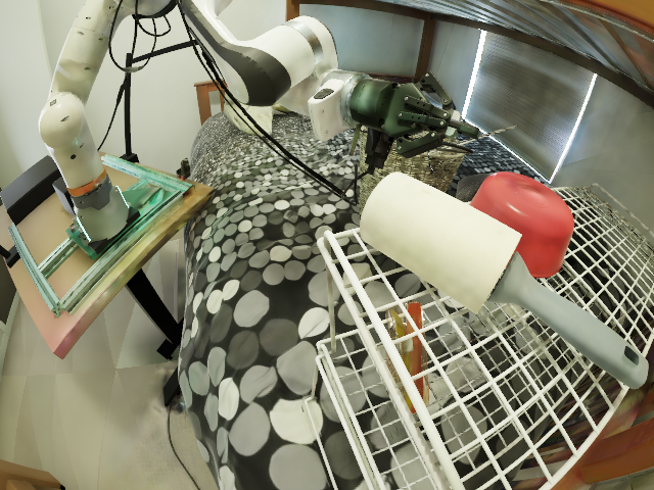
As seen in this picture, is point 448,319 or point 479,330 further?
point 479,330

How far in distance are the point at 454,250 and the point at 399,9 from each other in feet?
6.565

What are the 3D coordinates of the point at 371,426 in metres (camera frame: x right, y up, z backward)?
(0.073, -0.297, -0.394)

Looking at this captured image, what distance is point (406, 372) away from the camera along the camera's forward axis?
5.21 inches

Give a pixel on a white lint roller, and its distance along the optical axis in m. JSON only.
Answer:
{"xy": [458, 242], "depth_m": 0.153}

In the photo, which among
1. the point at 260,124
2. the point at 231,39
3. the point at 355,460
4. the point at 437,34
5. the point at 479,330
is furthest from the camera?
the point at 437,34

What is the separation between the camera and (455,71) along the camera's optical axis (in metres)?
1.537

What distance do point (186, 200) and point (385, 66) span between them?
177.8 centimetres

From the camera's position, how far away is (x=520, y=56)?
101.2cm

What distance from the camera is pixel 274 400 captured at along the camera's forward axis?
43.8 cm

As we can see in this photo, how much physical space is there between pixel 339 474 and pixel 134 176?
114.3cm

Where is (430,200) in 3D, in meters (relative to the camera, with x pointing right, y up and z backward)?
(0.066, 0.028, -0.171)

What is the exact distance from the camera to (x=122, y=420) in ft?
2.996

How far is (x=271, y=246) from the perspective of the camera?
26.65 inches

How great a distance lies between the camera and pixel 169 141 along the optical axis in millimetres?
1669

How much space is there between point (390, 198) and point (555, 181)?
1.490 m

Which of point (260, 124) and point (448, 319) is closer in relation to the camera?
point (448, 319)

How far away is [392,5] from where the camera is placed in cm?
133.2
